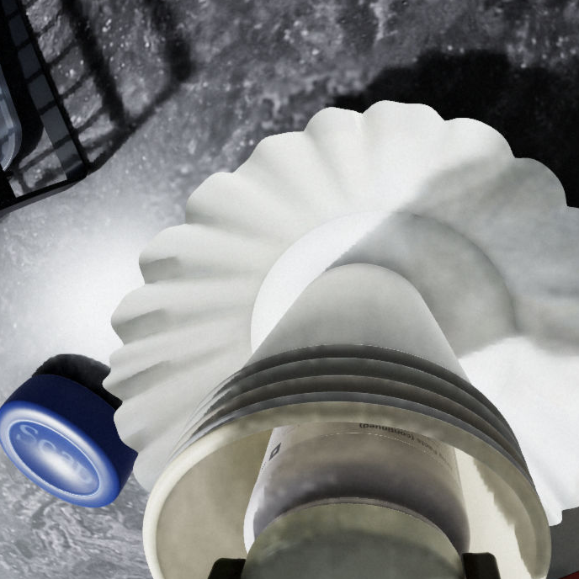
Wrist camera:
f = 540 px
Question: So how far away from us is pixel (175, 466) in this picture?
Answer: around 9.1 cm

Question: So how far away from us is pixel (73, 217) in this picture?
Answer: around 22.4 cm

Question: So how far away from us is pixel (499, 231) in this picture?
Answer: around 18.0 cm

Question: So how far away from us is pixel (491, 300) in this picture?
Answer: around 20.8 cm

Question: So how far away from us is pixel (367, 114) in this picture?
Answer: around 14.4 cm

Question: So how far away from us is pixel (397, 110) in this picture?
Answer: around 14.4 cm

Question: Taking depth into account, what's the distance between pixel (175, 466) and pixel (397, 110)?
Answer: around 10.9 cm

